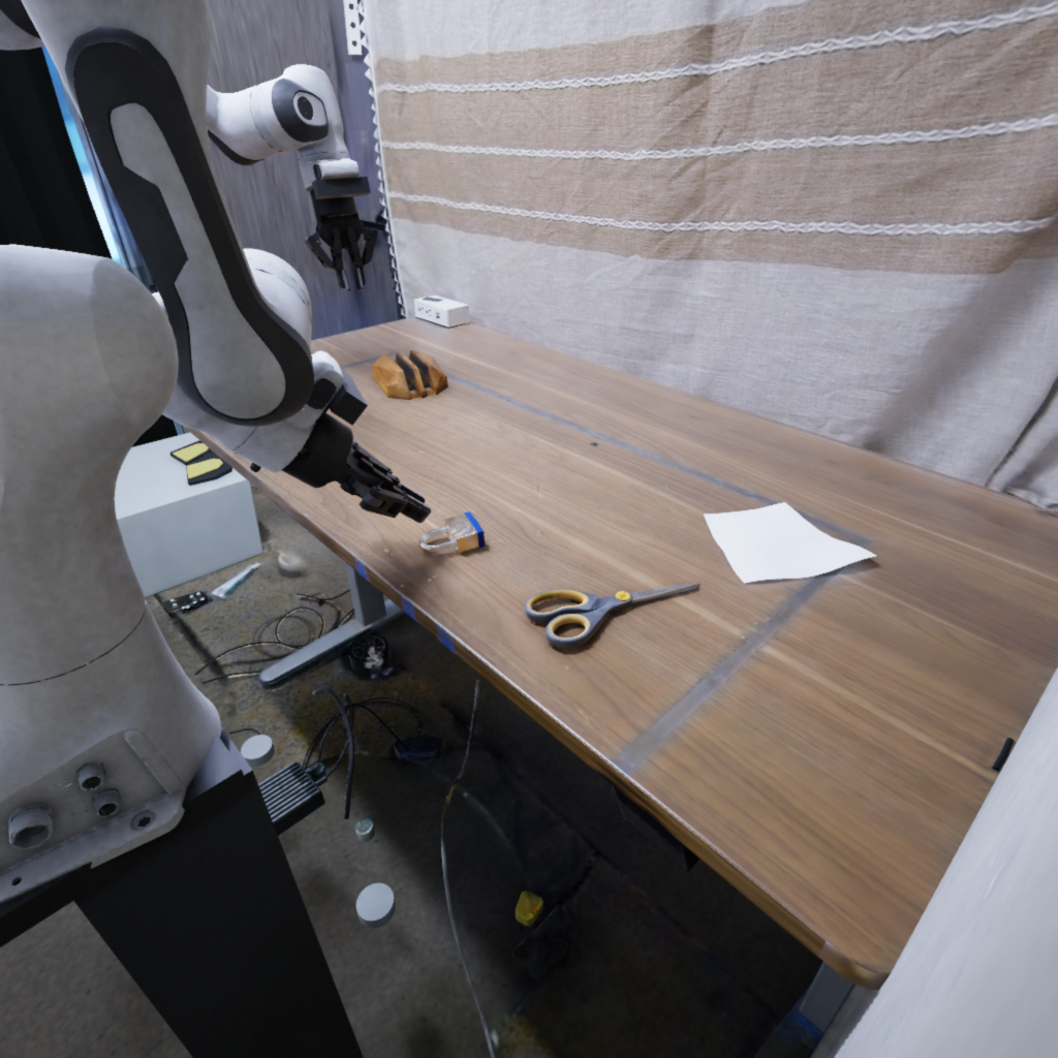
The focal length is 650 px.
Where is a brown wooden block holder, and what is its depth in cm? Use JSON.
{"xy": [424, 379], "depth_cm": 127.6}
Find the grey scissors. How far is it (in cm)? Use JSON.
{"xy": [582, 612], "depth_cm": 69.4}
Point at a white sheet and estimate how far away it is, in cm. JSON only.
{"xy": [758, 556], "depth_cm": 78.0}
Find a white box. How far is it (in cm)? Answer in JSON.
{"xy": [429, 310], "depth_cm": 161.8}
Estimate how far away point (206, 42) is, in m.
0.429
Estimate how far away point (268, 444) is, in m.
0.619
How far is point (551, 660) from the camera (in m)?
0.646
